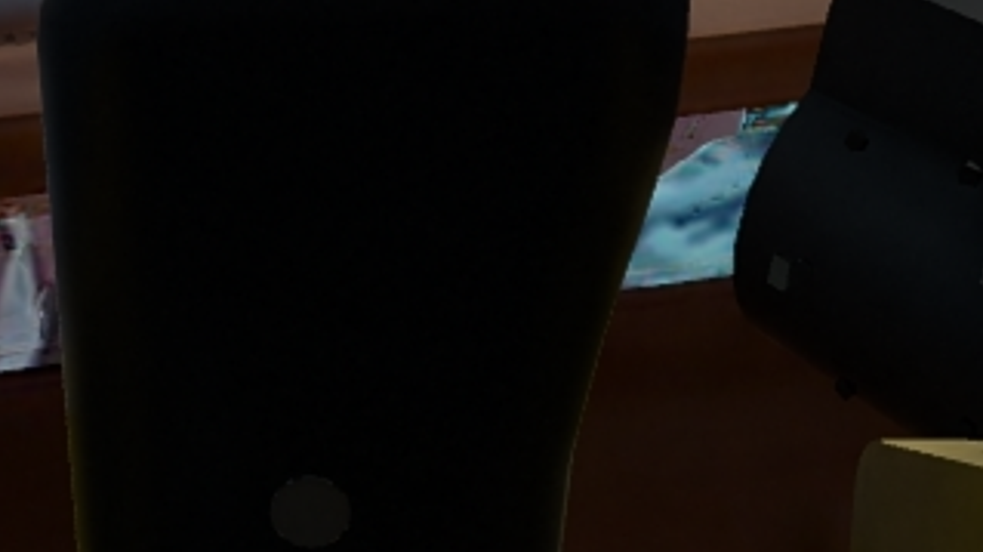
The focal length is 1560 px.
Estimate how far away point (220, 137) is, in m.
0.075
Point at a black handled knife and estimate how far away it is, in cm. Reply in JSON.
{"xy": [414, 192], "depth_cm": 7.6}
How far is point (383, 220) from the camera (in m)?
0.076
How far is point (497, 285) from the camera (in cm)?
7.7
